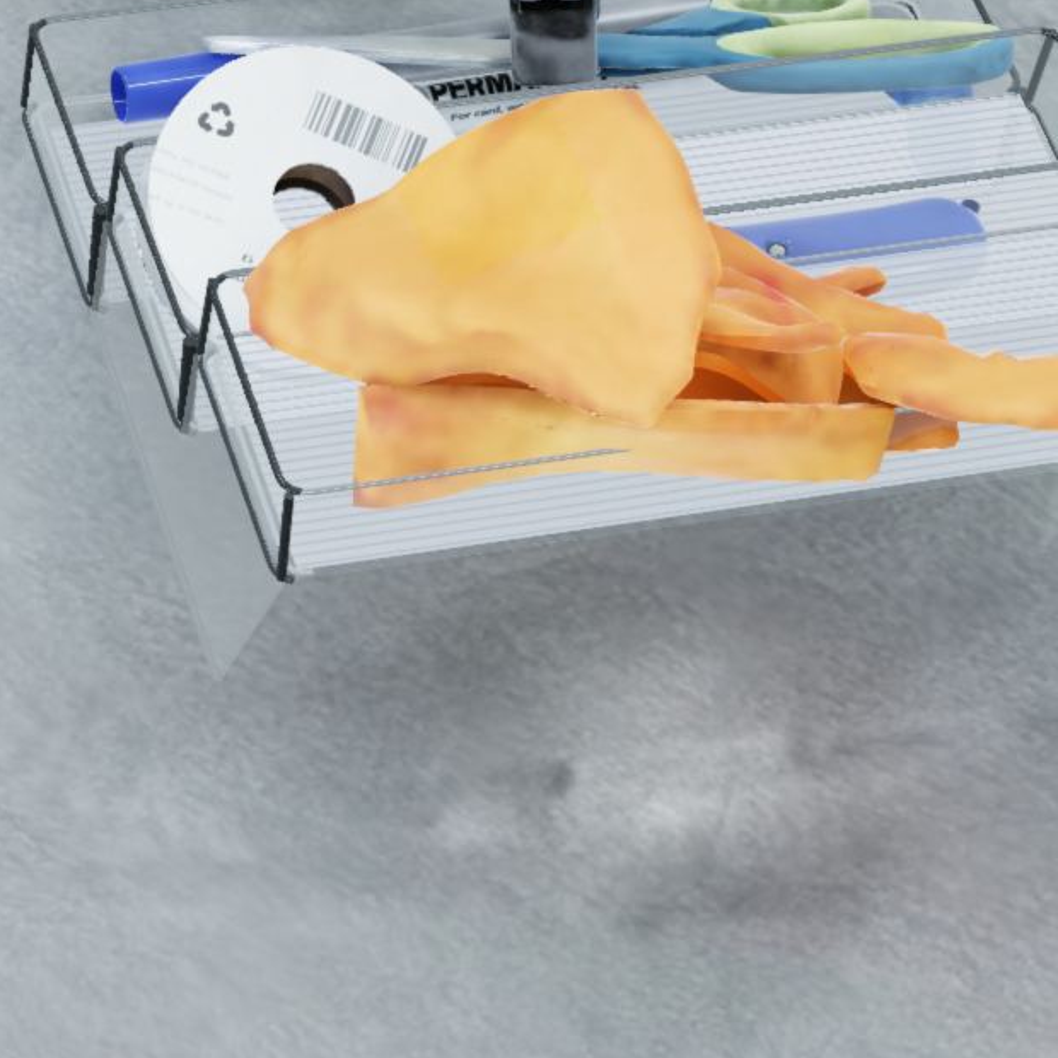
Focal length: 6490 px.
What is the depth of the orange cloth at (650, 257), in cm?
157.6
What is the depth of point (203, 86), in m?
1.599
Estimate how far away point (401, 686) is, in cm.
160.1
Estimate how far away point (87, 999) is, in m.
1.531
